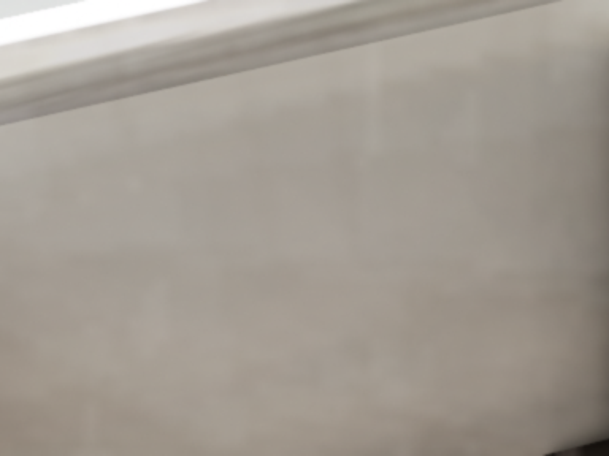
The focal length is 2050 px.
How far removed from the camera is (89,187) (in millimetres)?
760

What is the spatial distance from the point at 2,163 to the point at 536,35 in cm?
20.3

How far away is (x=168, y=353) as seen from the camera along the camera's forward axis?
0.824m

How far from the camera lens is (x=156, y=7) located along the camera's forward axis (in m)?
0.718

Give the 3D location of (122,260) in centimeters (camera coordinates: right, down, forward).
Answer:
(-7.0, 1.2, 78.7)

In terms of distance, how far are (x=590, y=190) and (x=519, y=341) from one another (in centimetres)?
8.1

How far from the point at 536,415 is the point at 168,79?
0.853 ft

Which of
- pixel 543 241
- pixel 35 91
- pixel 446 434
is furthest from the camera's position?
pixel 446 434

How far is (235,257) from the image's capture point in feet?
2.623

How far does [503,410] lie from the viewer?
0.893 meters

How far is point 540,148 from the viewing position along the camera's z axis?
80.0cm

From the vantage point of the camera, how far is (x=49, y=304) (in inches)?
31.20

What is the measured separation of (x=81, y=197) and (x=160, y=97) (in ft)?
0.169

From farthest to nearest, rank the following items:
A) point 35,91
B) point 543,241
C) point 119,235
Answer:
1. point 543,241
2. point 119,235
3. point 35,91

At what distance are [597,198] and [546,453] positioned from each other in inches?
5.77

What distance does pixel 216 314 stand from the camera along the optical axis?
816 mm

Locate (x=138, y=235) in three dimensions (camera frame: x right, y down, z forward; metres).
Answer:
(-0.063, 0.003, 0.781)

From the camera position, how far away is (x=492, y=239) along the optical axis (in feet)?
2.710

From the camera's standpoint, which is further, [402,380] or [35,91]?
[402,380]

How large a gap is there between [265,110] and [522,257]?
0.142 m

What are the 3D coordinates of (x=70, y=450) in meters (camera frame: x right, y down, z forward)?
(-0.096, 0.092, 0.846)

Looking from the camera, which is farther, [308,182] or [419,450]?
[419,450]

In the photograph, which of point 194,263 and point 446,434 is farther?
point 446,434
